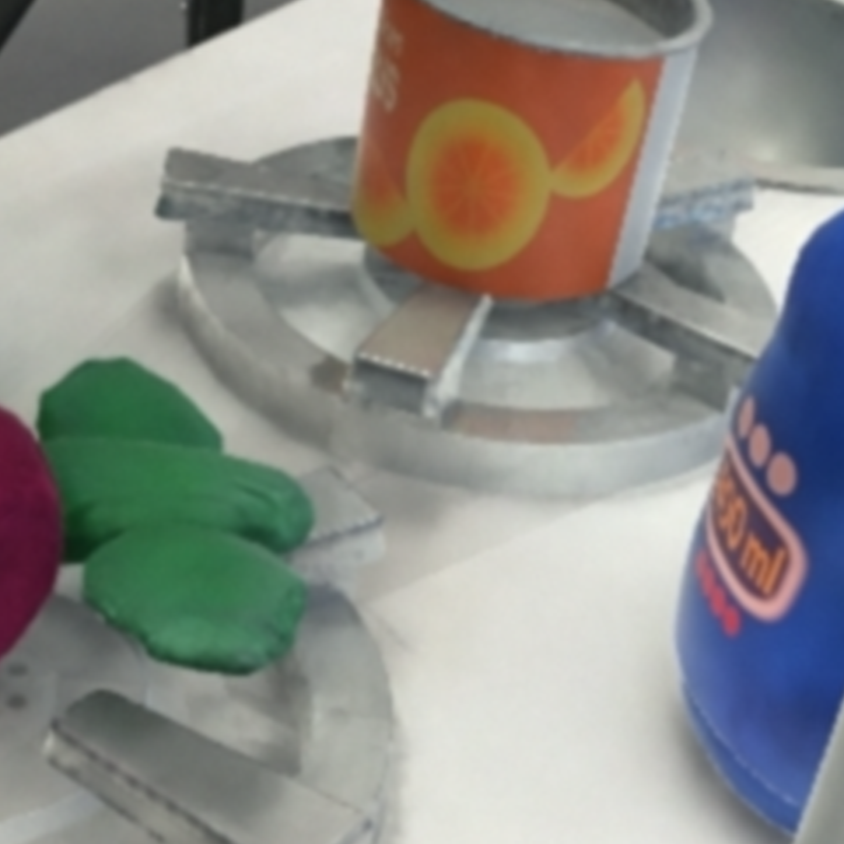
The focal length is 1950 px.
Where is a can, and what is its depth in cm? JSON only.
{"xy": [453, 197], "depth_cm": 37.8}
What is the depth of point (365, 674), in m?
0.31
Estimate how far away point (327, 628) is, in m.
0.32
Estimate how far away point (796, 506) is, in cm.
28.8
